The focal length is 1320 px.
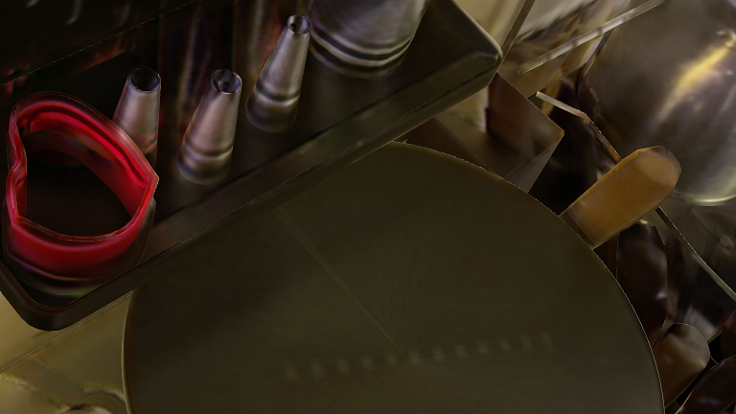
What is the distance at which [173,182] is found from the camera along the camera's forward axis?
1.690 feet

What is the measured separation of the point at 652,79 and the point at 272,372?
17.96 inches

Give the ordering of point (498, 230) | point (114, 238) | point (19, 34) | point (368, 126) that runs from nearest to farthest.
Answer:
point (114, 238)
point (19, 34)
point (368, 126)
point (498, 230)

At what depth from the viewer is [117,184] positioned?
0.499 metres

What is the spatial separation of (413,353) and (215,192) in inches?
8.78

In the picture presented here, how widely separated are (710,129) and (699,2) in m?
0.106

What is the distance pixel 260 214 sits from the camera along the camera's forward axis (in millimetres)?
517

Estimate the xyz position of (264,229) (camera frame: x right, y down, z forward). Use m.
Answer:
(-0.057, 0.012, 0.727)

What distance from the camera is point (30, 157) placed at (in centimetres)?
50.4

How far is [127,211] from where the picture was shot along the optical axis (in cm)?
49.9

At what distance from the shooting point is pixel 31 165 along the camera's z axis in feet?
1.647

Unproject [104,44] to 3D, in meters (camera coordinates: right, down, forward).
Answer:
(-0.106, -0.066, 0.531)

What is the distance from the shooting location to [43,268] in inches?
18.15

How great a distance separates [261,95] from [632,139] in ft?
1.877

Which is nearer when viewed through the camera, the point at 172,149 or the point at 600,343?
the point at 172,149

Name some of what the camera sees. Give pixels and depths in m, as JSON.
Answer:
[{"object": "red cutter", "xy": [59, 130], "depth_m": 0.498}, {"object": "wooden utensil", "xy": [608, 199], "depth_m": 0.789}]

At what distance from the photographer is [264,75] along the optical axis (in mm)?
524

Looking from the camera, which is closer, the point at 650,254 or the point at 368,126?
the point at 368,126
